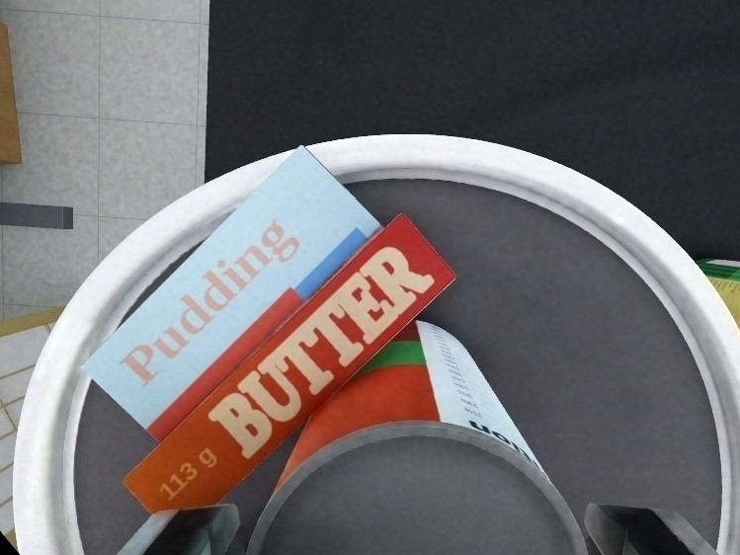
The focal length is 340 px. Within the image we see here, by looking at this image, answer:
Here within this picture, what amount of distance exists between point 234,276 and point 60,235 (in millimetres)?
1437

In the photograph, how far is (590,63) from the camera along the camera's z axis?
0.880 feet

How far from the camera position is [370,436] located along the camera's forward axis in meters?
0.063

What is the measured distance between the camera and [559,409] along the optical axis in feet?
0.462

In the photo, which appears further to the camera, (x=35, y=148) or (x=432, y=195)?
(x=35, y=148)

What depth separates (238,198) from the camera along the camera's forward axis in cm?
13.1

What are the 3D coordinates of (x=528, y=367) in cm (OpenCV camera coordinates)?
(6.6, 3.6, 14.0)

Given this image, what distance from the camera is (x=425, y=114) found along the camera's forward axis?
0.941 feet

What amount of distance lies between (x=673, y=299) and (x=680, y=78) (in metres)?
0.271

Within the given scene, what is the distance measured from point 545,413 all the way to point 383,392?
0.328 feet

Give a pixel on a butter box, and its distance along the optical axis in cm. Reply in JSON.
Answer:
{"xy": [298, 381], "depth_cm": 9.1}

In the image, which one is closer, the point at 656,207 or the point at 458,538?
the point at 458,538

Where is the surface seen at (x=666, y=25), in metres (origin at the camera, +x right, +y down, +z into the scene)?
(0.257, -0.220, 0.258)

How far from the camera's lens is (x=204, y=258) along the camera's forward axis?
0.092m

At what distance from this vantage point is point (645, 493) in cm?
14.2

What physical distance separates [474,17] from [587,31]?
0.324 ft

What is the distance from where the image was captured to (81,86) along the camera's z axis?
1088 mm

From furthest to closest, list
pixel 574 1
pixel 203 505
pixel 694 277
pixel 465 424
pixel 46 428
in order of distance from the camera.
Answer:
pixel 574 1, pixel 46 428, pixel 694 277, pixel 203 505, pixel 465 424
